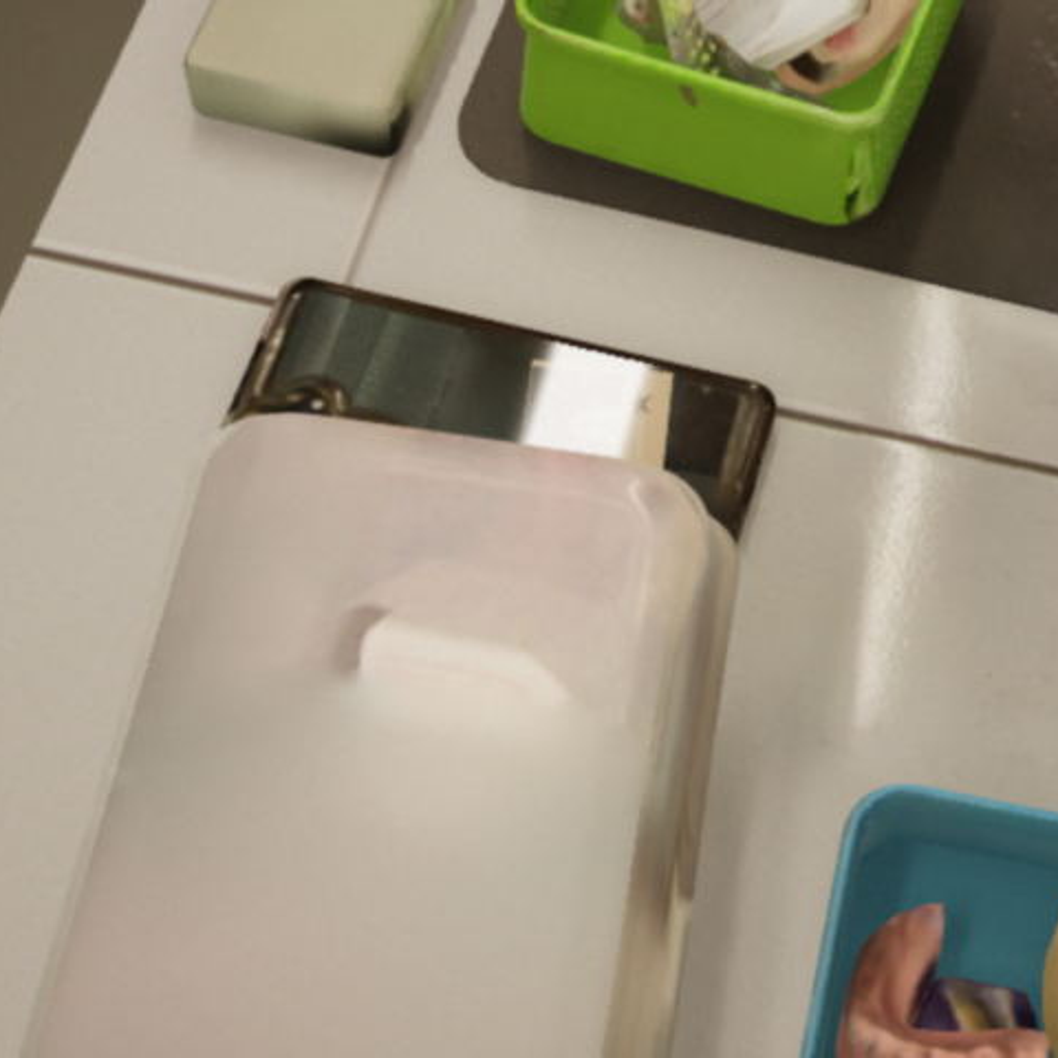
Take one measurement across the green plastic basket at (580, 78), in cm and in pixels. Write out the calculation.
Real span ~ 14.0 cm
Edges: (520, 112), (916, 112)
Span in pixels = 916 - 520 = 396 px
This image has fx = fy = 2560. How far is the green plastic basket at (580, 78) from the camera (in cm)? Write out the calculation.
Depth = focal length * real span / span in pixels = 2560 * 14.0 / 396 = 90.5 cm
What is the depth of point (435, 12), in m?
0.924
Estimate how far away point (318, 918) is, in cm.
63.7
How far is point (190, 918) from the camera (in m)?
0.636
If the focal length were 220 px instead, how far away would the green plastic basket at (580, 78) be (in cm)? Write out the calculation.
Depth = focal length * real span / span in pixels = 220 * 14.0 / 396 = 7.8 cm
